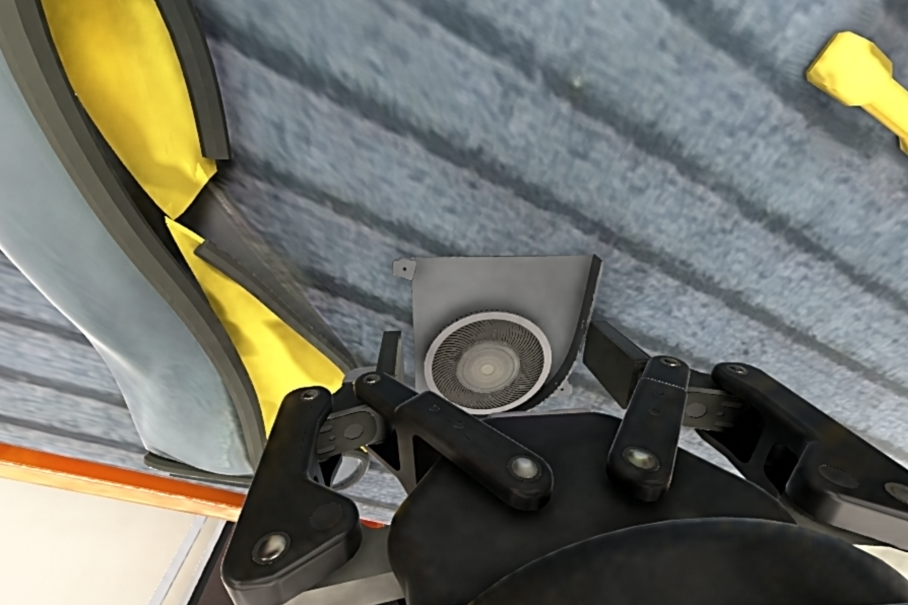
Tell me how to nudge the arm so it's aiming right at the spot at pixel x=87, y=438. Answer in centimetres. The gripper is lined up with the spot at pixel x=87, y=438 once it moves 21.8 cm left and 6.1 cm down.
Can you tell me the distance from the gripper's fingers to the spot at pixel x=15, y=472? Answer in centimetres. The spot at pixel x=15, y=472 lies roughly 29.0 cm from the fingertips.
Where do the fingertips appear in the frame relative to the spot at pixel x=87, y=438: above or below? In the frame, the fingertips are above the spot at pixel x=87, y=438.
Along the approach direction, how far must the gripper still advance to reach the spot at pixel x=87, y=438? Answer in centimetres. Measured along the approach axis, the fingertips are short of the spot at pixel x=87, y=438 by 0.6 cm.
